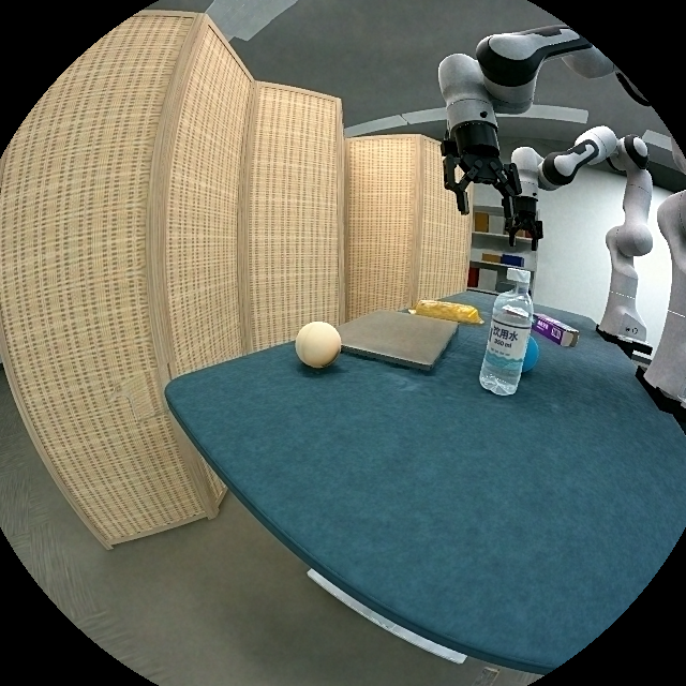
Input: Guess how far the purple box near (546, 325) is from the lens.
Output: roughly 22.6 inches
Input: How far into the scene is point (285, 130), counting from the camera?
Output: roughly 34.8 inches
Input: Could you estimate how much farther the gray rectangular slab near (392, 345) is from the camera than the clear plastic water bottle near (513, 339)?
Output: roughly 6.1 inches
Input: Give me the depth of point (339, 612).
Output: roughly 19.6 inches
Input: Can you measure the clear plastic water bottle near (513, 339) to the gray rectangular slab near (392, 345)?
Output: roughly 7.8 inches
